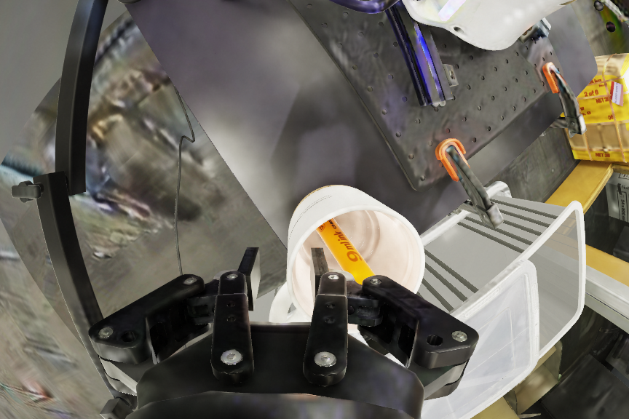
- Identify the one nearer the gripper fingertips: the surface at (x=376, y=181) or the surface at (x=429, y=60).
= surface at (x=376, y=181)
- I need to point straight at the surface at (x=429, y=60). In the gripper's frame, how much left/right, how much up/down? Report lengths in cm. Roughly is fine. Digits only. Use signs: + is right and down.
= 13, -15
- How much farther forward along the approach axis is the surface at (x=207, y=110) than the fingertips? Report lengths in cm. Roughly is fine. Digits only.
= 11
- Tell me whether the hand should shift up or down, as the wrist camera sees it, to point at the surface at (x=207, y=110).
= up
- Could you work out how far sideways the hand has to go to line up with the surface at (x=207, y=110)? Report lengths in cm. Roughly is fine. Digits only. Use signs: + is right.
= -8
